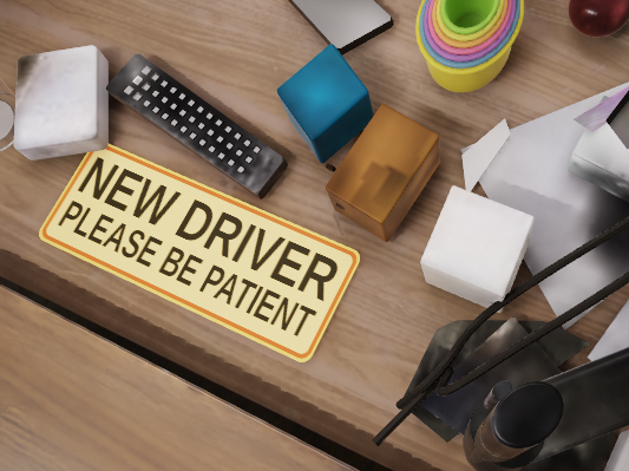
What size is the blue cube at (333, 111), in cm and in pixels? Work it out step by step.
Real span: about 7.3 cm
Endpoints: (301, 69), (353, 138)
Span in the image = sqrt((353 - 301)^2 + (138 - 69)^2) = 86 px
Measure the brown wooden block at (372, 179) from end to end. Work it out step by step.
Real span: about 9.5 cm
Endpoints: (347, 218), (411, 120)
Span in the image = sqrt((411 - 347)^2 + (218 - 120)^2) = 117 px
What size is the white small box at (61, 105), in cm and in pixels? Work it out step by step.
Real span: about 9.7 cm
Endpoints: (61, 49), (61, 155)
Span in the image = 155 - 49 = 106 px
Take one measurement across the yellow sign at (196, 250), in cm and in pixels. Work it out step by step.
Real span: about 10.1 cm
Endpoints: (173, 301), (224, 193)
Span in the image = sqrt((224 - 173)^2 + (301 - 193)^2) = 119 px
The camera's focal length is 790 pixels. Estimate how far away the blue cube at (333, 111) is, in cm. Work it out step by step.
Distance from the camera = focal length * real span / span in the image = 790 * 7.3 / 86 = 67.1 cm
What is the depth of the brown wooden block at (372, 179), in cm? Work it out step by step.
Distance from the camera = focal length * real span / span in the image = 790 * 9.5 / 117 = 64.1 cm
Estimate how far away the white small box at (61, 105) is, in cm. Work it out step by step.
Distance from the camera = focal length * real span / span in the image = 790 * 9.7 / 106 = 72.3 cm
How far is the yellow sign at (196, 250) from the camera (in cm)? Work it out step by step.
Distance from the camera = focal length * real span / span in the image = 790 * 10.1 / 119 = 67.1 cm
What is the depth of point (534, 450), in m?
0.505
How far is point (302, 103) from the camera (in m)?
0.639
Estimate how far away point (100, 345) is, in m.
0.595
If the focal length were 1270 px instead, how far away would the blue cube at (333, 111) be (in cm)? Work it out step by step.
Distance from the camera = focal length * real span / span in the image = 1270 * 7.3 / 86 = 107.8 cm
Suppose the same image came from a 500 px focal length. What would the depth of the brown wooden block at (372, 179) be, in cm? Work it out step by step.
Distance from the camera = focal length * real span / span in the image = 500 * 9.5 / 117 = 40.6 cm
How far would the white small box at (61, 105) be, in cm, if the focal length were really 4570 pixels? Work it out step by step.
Distance from the camera = focal length * real span / span in the image = 4570 * 9.7 / 106 = 418.2 cm
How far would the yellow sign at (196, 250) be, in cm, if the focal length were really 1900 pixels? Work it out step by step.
Distance from the camera = focal length * real span / span in the image = 1900 * 10.1 / 119 = 161.3 cm
